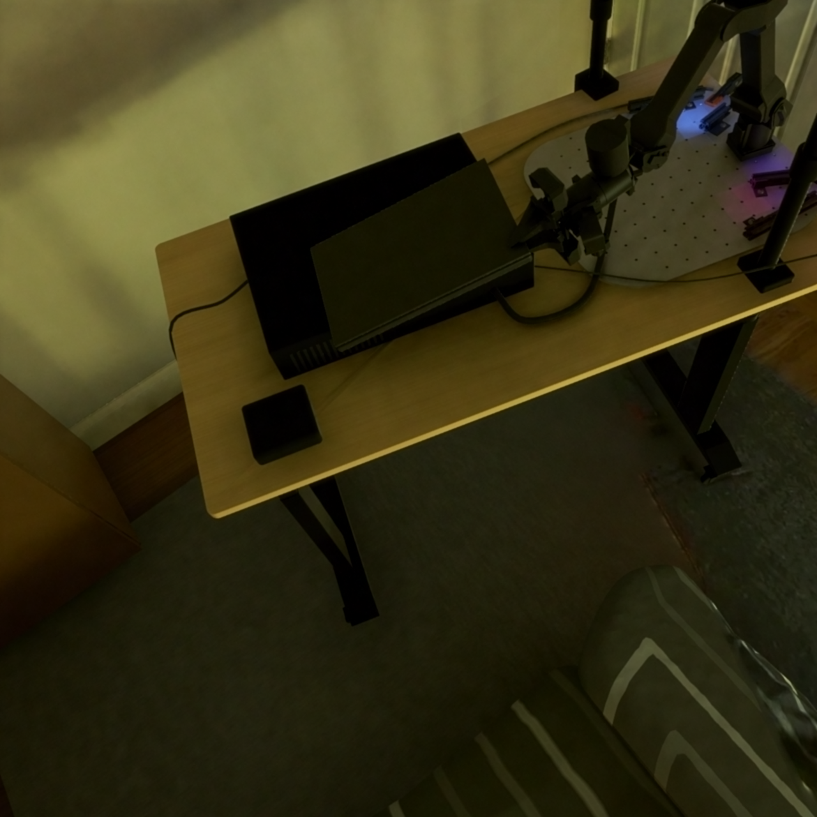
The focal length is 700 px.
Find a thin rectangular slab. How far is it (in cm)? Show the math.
Location: (450, 219)
Edge pixels: (322, 298), (509, 208)
Apparent size = sqrt((509 - 322)^2 + (298 - 208)^2) = 208 px
Real size ≈ 33.9 cm
Depth = focal length * real size / apparent size = 700 * 33.9 / 208 = 114.1 cm
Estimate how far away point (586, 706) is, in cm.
136.7
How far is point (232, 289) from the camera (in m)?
1.38
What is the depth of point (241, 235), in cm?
132.4
